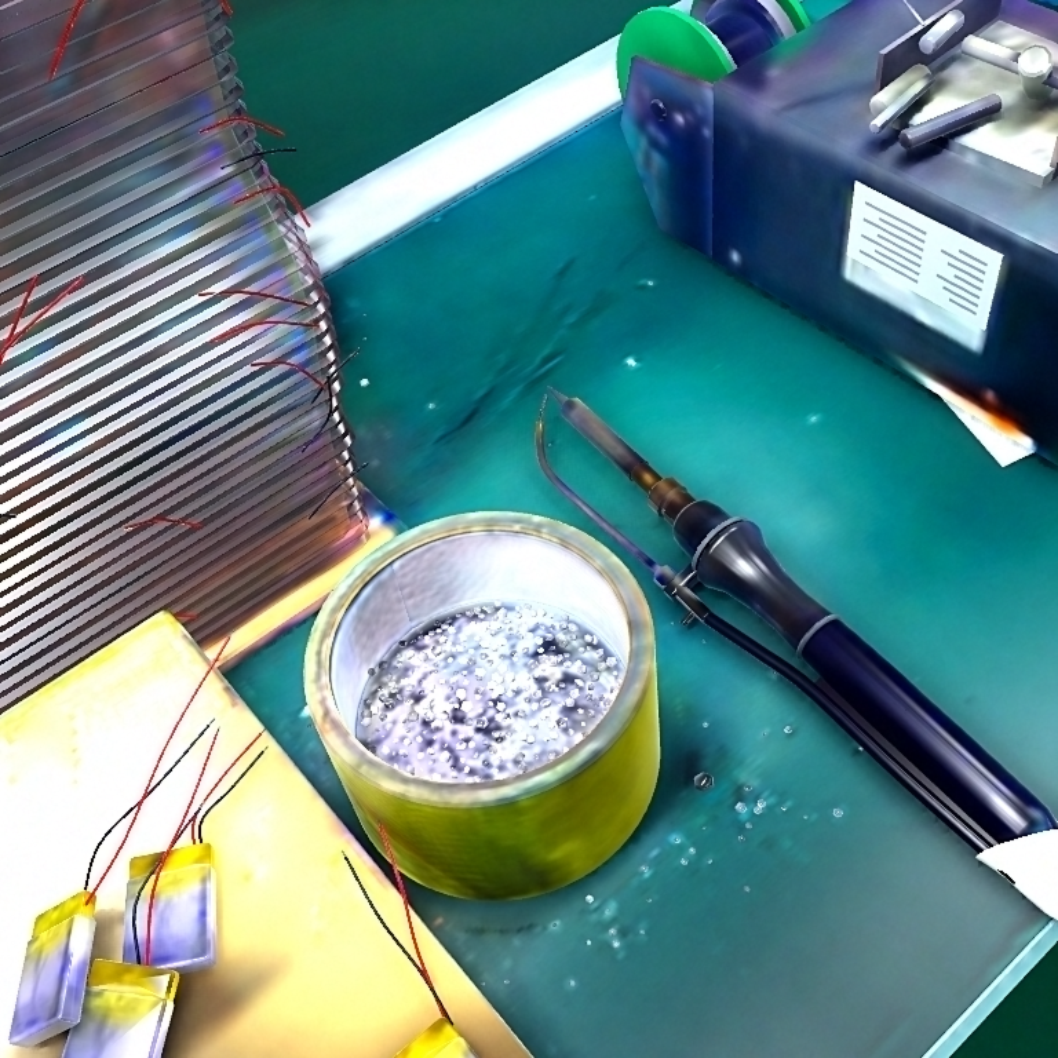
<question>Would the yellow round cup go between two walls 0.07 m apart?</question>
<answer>no</answer>
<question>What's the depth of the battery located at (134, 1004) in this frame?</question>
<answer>around 0.260 m</answer>
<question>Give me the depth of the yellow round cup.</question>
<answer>around 0.296 m</answer>
